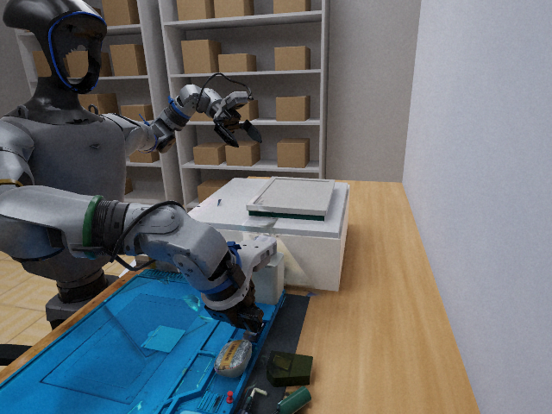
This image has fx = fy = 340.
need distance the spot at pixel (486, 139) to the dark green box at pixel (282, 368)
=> 38.5 cm
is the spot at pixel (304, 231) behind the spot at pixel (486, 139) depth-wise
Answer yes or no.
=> yes
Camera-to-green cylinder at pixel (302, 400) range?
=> 39.6 cm
